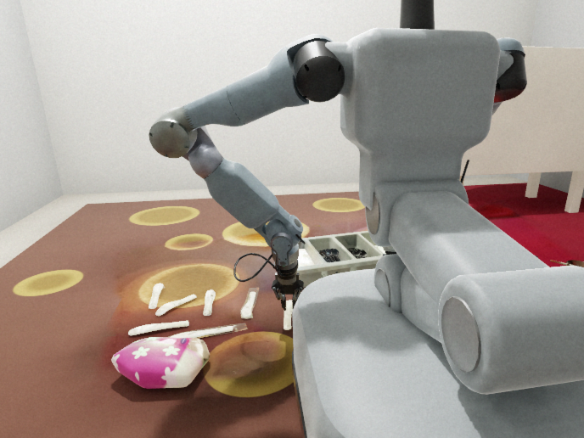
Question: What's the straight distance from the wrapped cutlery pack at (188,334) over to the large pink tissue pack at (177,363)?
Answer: I get 0.206 m.

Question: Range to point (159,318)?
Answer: 1.297 m from the camera.

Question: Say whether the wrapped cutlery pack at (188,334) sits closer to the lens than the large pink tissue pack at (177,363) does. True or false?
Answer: false

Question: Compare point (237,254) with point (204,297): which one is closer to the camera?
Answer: Point (204,297) is closer.

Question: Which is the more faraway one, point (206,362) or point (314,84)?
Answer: The more distant is point (206,362).

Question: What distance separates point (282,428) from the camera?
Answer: Close to 0.847 m.

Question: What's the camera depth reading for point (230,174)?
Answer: Looks like 0.938 m.

